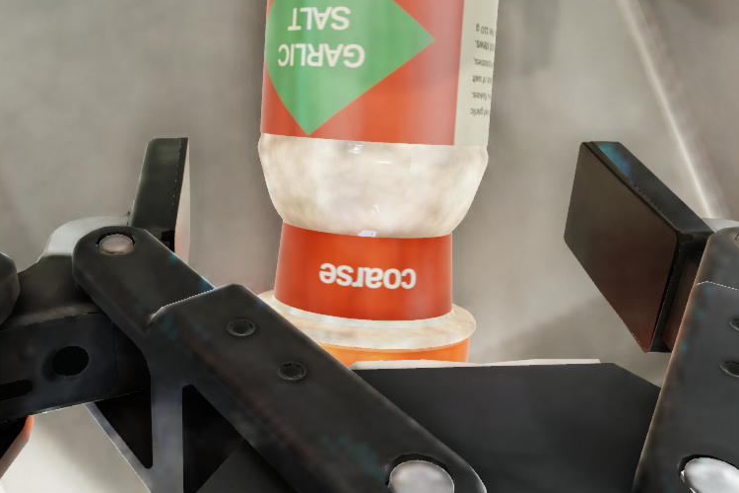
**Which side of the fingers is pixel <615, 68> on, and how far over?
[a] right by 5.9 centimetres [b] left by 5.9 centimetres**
a

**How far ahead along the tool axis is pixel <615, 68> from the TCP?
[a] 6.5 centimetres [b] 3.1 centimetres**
b

